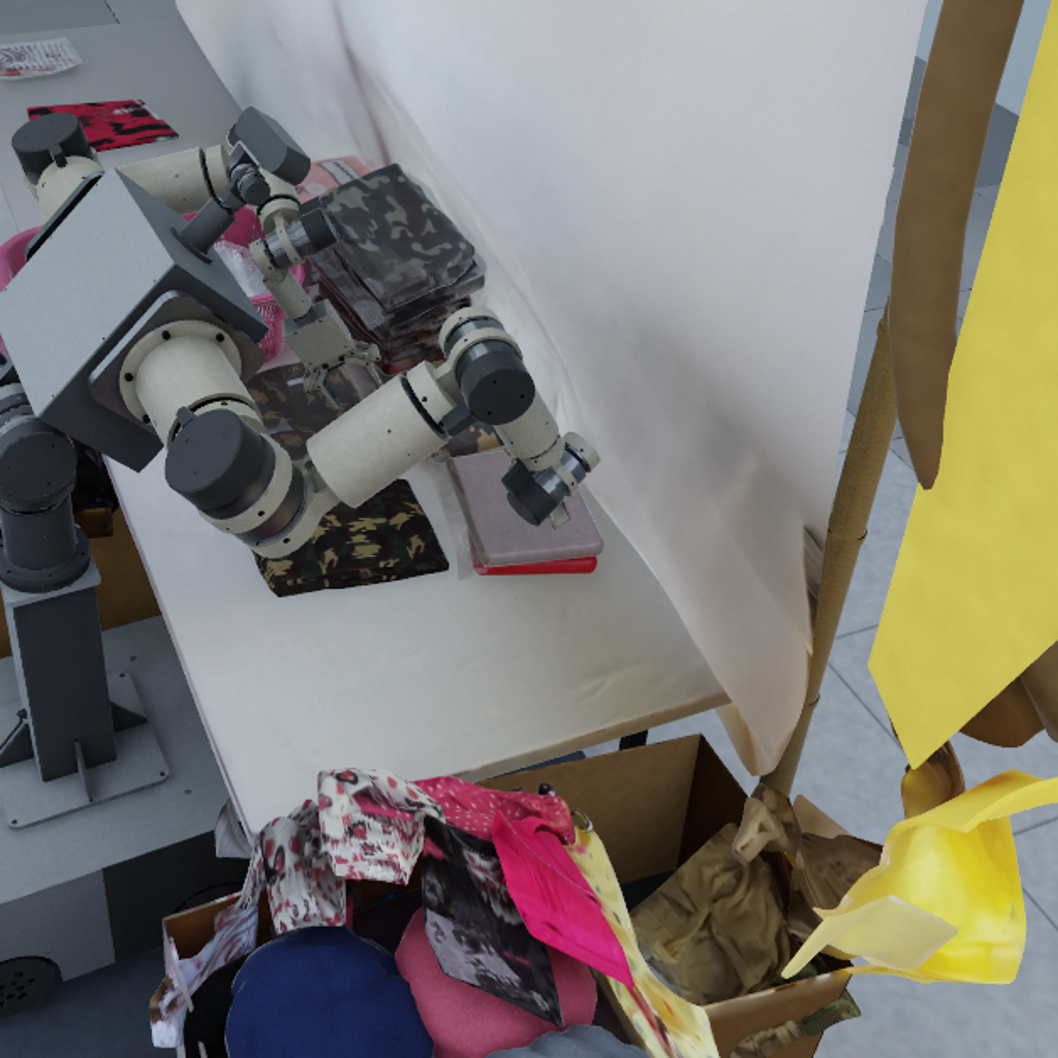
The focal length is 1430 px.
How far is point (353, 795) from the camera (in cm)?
159.4
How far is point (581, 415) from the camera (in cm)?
228.9
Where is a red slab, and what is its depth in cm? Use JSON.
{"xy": [572, 564], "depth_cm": 218.5}
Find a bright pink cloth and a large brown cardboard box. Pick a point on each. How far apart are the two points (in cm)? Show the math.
Bright pink cloth: pixel (549, 868), depth: about 156.5 cm
Large brown cardboard box: pixel (196, 922), depth: about 164.3 cm
Difference in the image plane: about 40.8 cm
Depth difference = 164.3 - 156.5 = 7.8 cm
Total distance = sqrt(difference in the image plane^2 + depth difference^2) = sqrt(40.8^2 + 7.8^2) = 41.5 cm
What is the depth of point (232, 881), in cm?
231.9
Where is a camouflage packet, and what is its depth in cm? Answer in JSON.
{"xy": [387, 243], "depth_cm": 257.4}
